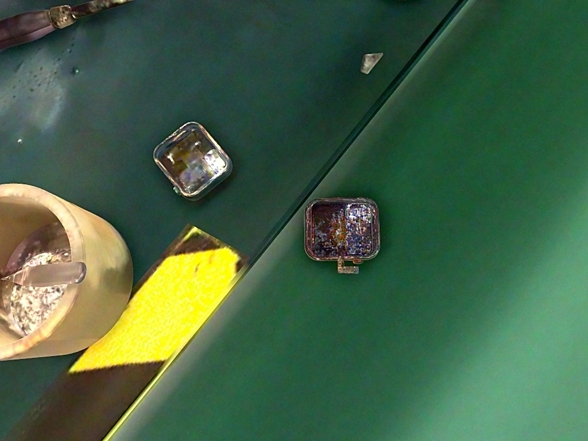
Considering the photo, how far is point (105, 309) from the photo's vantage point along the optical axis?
0.253 meters

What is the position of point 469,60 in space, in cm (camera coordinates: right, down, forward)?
(11.3, -10.3, 29.7)

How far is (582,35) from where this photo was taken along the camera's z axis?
29.4cm

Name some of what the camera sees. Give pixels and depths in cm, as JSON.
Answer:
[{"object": "tweezers", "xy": [50, 276], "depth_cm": 22.8}, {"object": "soldering iron", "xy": [22, 22], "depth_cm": 30.8}]

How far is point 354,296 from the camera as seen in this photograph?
0.269m

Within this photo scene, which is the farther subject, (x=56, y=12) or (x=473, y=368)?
(x=56, y=12)

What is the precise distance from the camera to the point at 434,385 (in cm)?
25.4

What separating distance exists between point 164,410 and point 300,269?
111mm

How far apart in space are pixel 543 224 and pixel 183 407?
0.763 feet

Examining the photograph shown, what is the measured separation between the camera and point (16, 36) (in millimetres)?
312

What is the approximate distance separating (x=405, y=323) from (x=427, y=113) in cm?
13.1

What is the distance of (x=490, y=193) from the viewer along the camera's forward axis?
27.6 centimetres

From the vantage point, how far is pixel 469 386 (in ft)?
0.829

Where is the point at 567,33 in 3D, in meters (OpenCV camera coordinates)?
(0.175, -0.119, 0.296)

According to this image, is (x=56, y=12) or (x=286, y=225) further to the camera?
(x=56, y=12)

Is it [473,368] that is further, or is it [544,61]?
[544,61]

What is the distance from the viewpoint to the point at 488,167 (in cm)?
28.0

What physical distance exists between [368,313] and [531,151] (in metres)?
0.140
